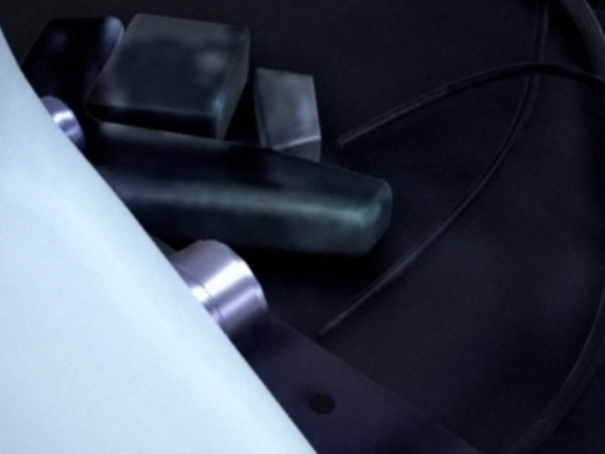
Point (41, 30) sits 781 mm from the camera.
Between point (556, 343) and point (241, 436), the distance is 214 mm.
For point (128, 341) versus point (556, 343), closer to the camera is point (128, 341).
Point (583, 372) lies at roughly 702 mm from the camera.
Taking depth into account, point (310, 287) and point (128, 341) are 222 mm apart.
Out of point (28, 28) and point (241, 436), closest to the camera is point (241, 436).
